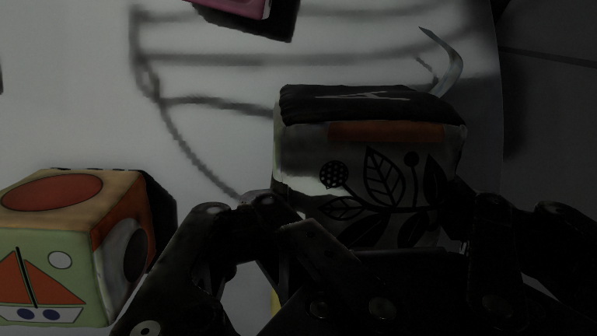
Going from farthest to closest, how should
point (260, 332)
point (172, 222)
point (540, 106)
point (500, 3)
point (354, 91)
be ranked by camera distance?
point (500, 3) > point (540, 106) > point (172, 222) > point (354, 91) > point (260, 332)

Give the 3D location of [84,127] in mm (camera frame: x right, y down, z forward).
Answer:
(-149, -28, 228)

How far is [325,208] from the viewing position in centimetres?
13.5

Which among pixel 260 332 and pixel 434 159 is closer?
pixel 260 332

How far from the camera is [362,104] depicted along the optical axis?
0.13m

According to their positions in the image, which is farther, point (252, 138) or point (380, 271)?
point (252, 138)

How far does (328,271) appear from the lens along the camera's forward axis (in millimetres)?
78

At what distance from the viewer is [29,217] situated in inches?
6.94

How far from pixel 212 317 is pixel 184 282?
0.01m

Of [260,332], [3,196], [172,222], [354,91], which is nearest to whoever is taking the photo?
[260,332]

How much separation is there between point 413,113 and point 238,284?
23.1 cm

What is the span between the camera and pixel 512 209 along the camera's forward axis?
12.0cm

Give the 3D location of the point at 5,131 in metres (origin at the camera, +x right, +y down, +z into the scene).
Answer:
(-0.203, -0.026, 0.228)

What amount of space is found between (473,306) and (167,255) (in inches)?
2.96

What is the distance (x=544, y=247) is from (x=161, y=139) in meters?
0.22

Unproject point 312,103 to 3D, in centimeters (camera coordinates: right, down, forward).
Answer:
(0.6, -2.7, 13.7)

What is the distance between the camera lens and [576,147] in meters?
0.54

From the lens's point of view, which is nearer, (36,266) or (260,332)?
(260,332)

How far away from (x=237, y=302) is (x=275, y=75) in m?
0.21

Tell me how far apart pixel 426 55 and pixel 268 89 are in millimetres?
105

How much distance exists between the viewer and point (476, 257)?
84 millimetres

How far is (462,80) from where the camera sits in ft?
0.72

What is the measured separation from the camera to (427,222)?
14.3 centimetres
